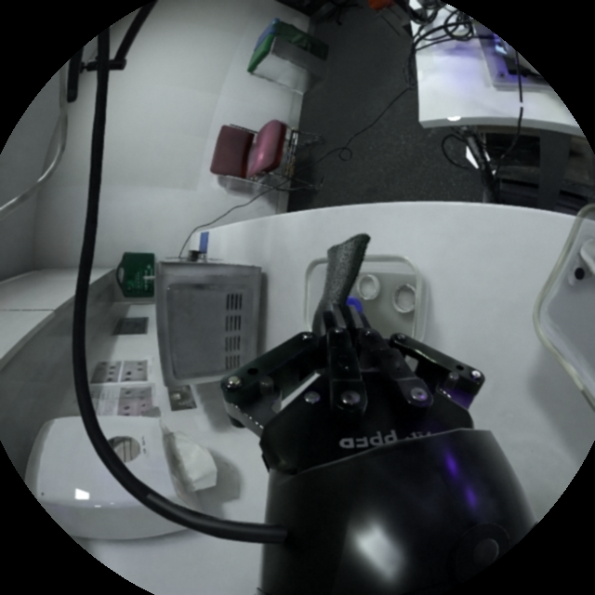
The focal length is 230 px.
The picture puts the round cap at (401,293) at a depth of 25.0 cm.
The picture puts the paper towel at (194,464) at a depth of 34.1 cm.
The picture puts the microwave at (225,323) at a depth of 49.2 cm.
